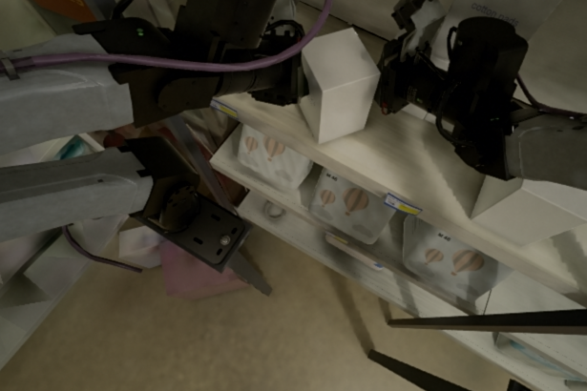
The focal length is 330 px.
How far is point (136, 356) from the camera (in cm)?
159.1
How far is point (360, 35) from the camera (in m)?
0.697
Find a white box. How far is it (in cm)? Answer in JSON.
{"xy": [355, 73], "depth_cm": 46.4}
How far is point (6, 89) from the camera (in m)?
0.203
